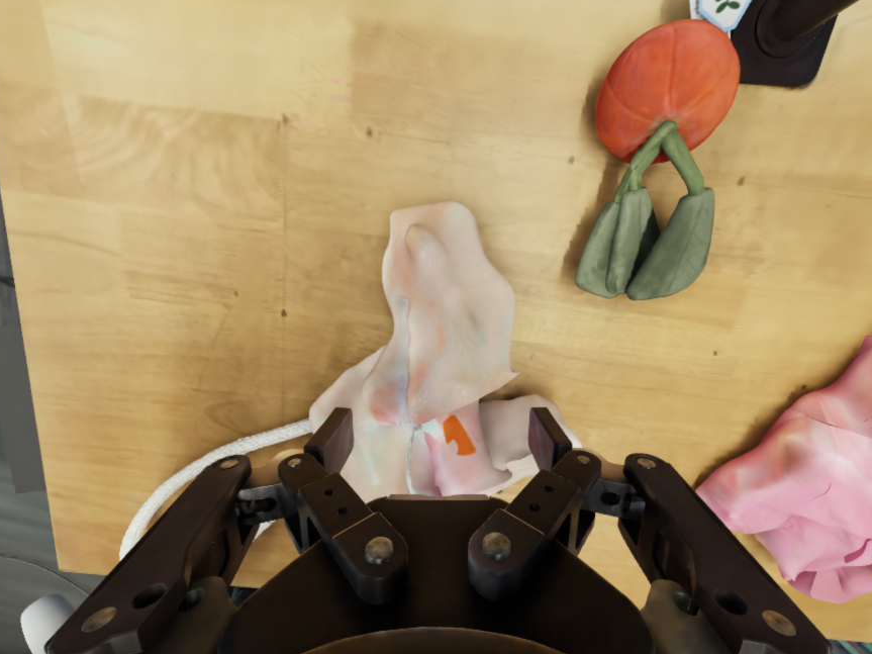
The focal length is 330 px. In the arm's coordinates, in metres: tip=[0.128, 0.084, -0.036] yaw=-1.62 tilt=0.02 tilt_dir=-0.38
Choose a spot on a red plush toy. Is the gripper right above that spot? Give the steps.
Red plush toy: at (650, 75)
Where the gripper would land: (441, 377)
Gap right in the image ≈ 0.127 m
Gap up in the image ≈ 0.184 m
Image right, in the arm's axes = (cos(yaw), sin(yaw)) = (cos(-1.62), sin(-1.62)) = (-0.049, -0.999)
Image up, in the arm's axes = (-sin(yaw), cos(yaw)) = (0.999, -0.049)
Move = gap right × image right + gap up × image up = 0.127 × (-0.049, -0.999) + 0.184 × (0.999, -0.049) = (0.178, -0.136) m
Goal = tip + move = (0.128, 0.084) + (0.178, -0.136) = (0.306, -0.052) m
Length of the move = √(0.178² + (-0.136)²) = 0.224 m
Lined up (within 0.02 m)? 0.224 ≥ 0.02, so no
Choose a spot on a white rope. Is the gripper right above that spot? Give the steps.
White rope: at (241, 446)
Where the gripper would land: (441, 377)
Gap right in the image ≈ -0.181 m
Gap up in the image ≈ -0.087 m
Image right, in the arm's axes = (cos(yaw), sin(yaw)) = (cos(-1.62), sin(-1.62)) = (-0.049, -0.999)
Image up, in the arm's axes = (-sin(yaw), cos(yaw)) = (0.999, -0.049)
Move = gap right × image right + gap up × image up = -0.181 × (-0.049, -0.999) + (-0.087) × (0.999, -0.049) = (-0.078, 0.185) m
Goal = tip + move = (0.128, 0.084) + (-0.078, 0.185) = (0.050, 0.269) m
Length of the move = √((-0.078)² + 0.185²) = 0.201 m
Lined up (within 0.02 m)? 0.201 ≥ 0.02, so no
